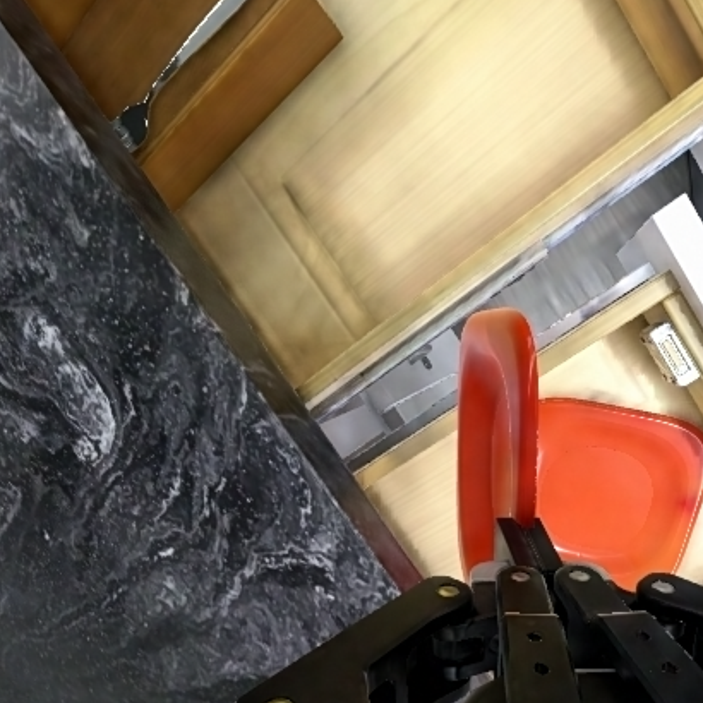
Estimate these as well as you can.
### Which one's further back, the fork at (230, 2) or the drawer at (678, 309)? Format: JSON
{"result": "fork"}

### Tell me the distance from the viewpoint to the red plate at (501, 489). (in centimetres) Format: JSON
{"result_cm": 22.8}

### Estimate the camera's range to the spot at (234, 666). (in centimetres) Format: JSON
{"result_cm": 32.6}

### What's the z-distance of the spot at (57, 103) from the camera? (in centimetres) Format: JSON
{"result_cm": 34.1}

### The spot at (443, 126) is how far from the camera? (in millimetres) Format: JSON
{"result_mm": 411}

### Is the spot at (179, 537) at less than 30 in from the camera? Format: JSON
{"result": true}

